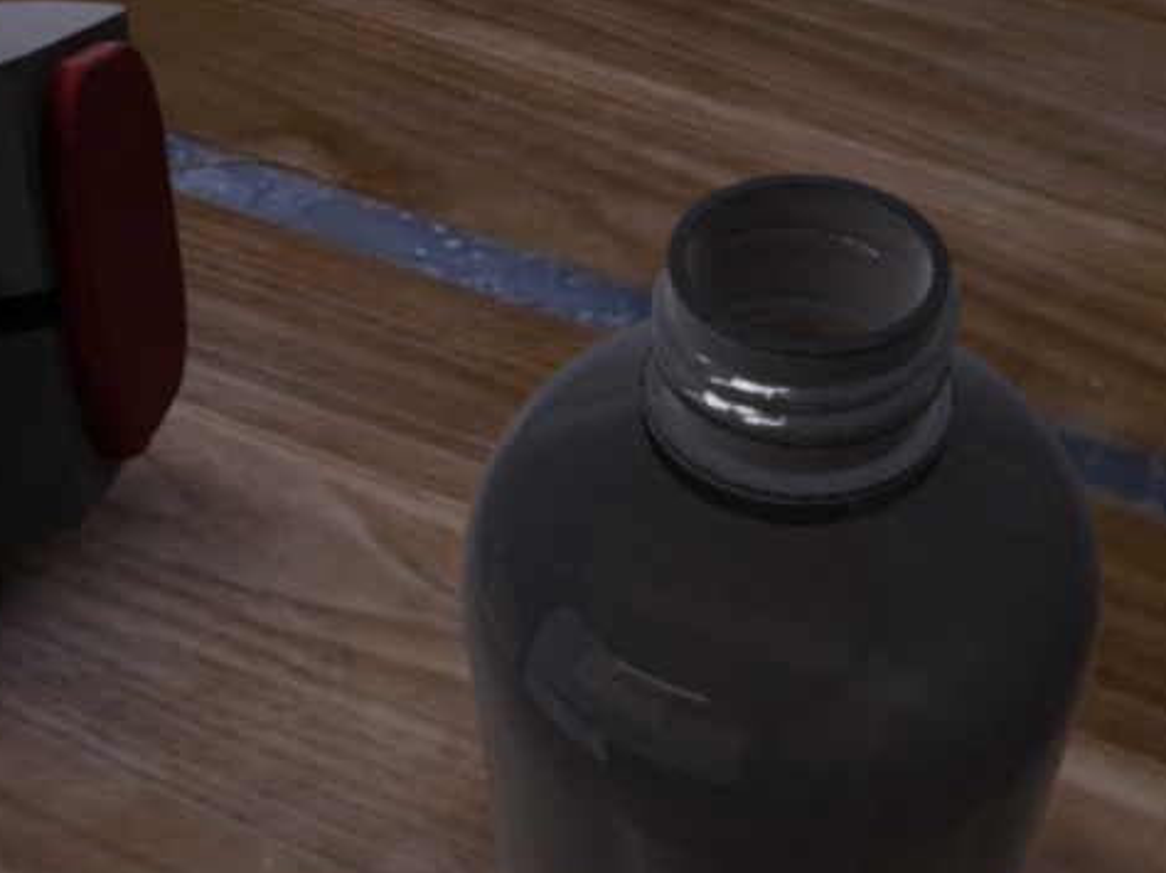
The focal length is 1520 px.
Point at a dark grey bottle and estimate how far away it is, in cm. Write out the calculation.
Pixel: (766, 857)
Opposite edges: (463, 613), (1102, 613)
Apparent span = 1102 - 463 = 639 px
Actual span ≈ 6.1 cm
Distance = focal length · actual span / apparent span = 1520 · 6.1 / 639 = 14.5 cm
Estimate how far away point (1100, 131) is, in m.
0.447
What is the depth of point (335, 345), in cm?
36.9
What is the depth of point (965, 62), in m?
0.470
